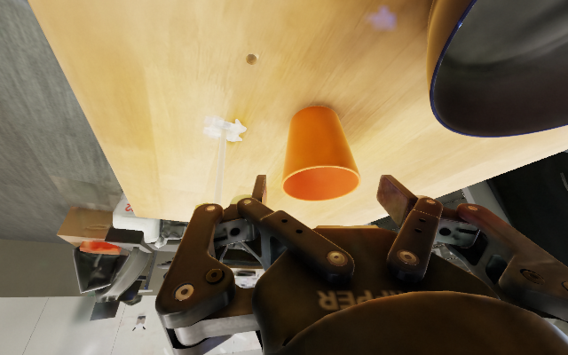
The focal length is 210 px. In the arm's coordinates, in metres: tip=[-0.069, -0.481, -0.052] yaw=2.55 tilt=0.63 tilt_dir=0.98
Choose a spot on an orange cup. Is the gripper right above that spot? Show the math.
Orange cup: at (311, 144)
Spot straight below the gripper: (318, 158)
Error right in the picture ≈ -0.005 m
Error up in the picture ≈ -0.001 m
Picture right, in the arm's axes = (cos(yaw), sin(yaw)) = (cos(2.55), sin(2.55)) = (-0.830, 0.558)
Picture up, in the arm's axes = (-sin(yaw), cos(yaw)) = (-0.558, -0.830)
Move = error right * picture right + error up * picture up = -0.005 * (-0.830, 0.558) + (-0.001) * (-0.558, -0.830) = (0.005, -0.002) m
New position = tip + move = (-0.069, -0.481) + (0.005, -0.002) = (-0.064, -0.483) m
Length of the move = sqrt(0.005^2 + (-0.002)^2) = 0.005 m
Lined up (within 0.02 m)? 0.005 < 0.02, so yes
